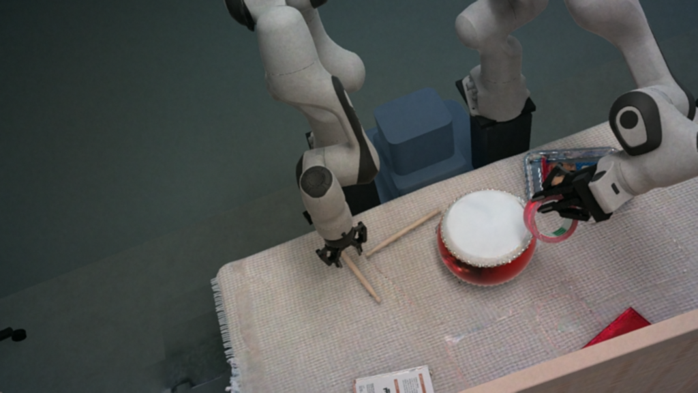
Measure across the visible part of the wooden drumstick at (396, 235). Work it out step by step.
True size ≈ 23.8 cm
Edge pixels: (365, 255), (440, 209)
Size in pixels = √((440 - 365)² + (255 - 209)²) = 88 px
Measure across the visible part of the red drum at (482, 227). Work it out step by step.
True size ≈ 23.7 cm
Edge pixels: (470, 191), (502, 283)
Size in pixels = √((502 - 470)² + (283 - 191)²) = 97 px
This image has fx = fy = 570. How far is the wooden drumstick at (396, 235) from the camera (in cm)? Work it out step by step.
Distance from the camera = focal length × true size / size in pixels = 570 × 23.8 / 88 = 154.2 cm
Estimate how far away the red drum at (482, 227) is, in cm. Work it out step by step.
Distance from the camera = focal length × true size / size in pixels = 570 × 23.7 / 97 = 139.3 cm
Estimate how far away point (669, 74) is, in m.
1.042
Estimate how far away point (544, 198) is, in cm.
117.7
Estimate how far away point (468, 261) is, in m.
1.309
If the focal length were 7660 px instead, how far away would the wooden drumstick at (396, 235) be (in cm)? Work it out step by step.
Distance from the camera = focal length × true size / size in pixels = 7660 × 23.8 / 88 = 2071.7 cm
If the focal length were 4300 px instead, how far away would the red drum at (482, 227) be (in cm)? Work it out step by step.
Distance from the camera = focal length × true size / size in pixels = 4300 × 23.7 / 97 = 1050.6 cm
